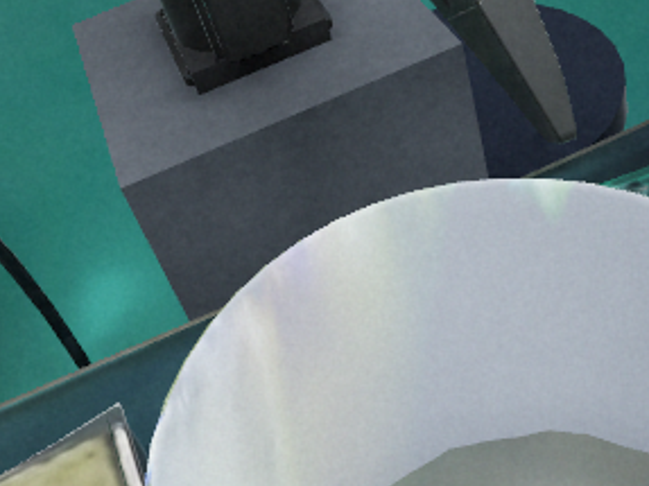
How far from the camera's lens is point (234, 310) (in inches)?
6.35

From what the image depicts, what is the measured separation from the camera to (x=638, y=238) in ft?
0.534

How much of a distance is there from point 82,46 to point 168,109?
0.270 ft

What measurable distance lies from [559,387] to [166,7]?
25.4 centimetres

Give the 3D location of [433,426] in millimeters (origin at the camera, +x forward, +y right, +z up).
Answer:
(211, 23, -38)

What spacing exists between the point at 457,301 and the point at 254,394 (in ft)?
0.142

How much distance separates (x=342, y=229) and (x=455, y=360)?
0.047 meters

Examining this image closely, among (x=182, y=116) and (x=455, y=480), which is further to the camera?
(x=182, y=116)

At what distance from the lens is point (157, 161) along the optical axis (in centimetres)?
37.1

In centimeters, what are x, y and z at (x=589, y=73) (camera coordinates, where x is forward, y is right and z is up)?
(85.0, 22.8, 14.6)

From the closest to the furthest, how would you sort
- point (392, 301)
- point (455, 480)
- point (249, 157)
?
point (392, 301)
point (455, 480)
point (249, 157)

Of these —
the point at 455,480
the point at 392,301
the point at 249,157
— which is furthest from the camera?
the point at 249,157

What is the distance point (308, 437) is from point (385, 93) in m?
0.210

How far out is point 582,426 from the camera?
0.209 metres

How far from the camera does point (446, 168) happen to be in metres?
0.412

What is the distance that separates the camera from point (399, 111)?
0.386 metres

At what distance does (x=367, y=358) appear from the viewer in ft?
0.631

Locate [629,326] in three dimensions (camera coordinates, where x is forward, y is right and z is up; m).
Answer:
(0.182, 0.055, -0.015)

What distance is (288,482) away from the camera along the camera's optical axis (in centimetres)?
19.1

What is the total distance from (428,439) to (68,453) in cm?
9.2

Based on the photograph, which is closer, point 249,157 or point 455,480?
point 455,480

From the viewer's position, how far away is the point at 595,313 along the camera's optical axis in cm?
18.4

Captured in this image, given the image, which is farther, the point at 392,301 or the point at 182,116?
the point at 182,116
